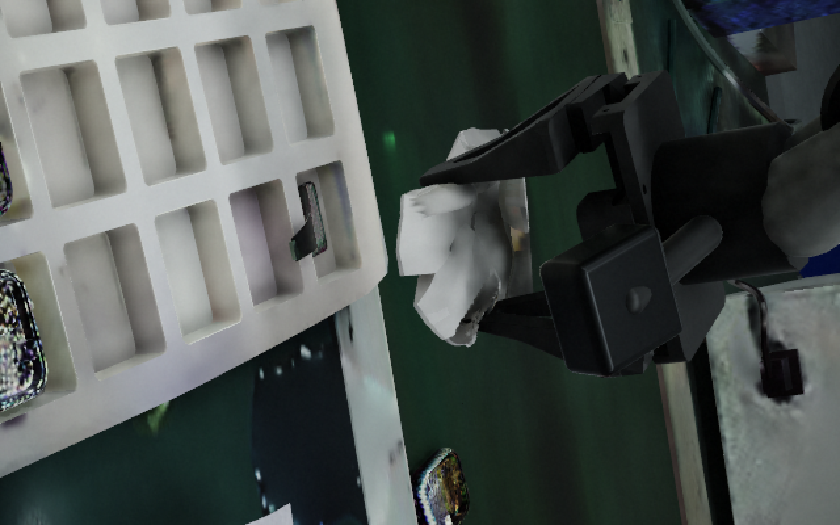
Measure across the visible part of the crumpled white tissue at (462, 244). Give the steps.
Actual span ≈ 6.7 cm
Endpoints: (458, 185), (471, 345)
Span in pixels = √((471 − 458)² + (345 − 185)²) = 161 px
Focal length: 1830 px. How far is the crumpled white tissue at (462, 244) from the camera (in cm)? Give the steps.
Distance = focal length × actual span / span in pixels = 1830 × 6.7 / 161 = 76.2 cm
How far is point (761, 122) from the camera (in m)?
1.588
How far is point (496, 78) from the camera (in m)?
1.095
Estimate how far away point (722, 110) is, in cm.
148.8
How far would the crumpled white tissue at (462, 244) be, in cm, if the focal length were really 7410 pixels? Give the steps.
Distance = focal length × actual span / span in pixels = 7410 × 6.7 / 161 = 308.4 cm
